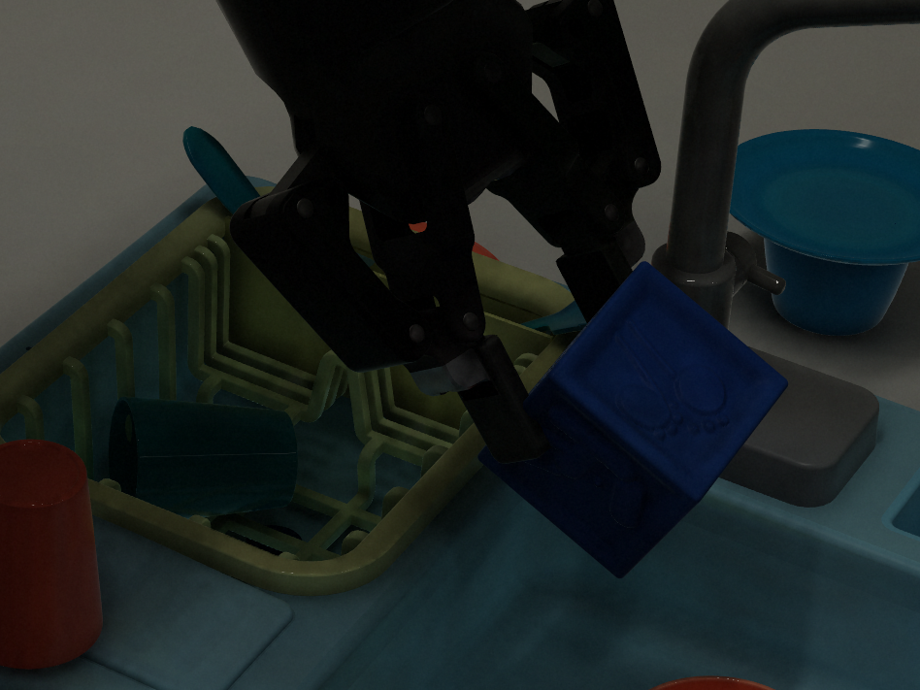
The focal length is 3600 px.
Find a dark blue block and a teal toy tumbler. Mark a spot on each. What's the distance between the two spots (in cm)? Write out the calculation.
Dark blue block: at (607, 468), depth ≈ 99.2 cm
Teal toy tumbler: at (238, 470), depth ≈ 112.6 cm
Offset across the image ≈ 10.8 cm
Depth offset = 112.6 - 99.2 = 13.4 cm
Straight-line distance = √(offset across the image² + depth offset²) = √(10.8² + 13.4²) = 17.2 cm
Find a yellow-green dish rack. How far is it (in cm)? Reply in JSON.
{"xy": [274, 365], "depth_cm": 118.8}
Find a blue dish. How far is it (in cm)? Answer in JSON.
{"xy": [843, 204], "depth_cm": 132.9}
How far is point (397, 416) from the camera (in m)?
1.170
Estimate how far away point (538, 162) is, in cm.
101.0
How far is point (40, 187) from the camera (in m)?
1.390
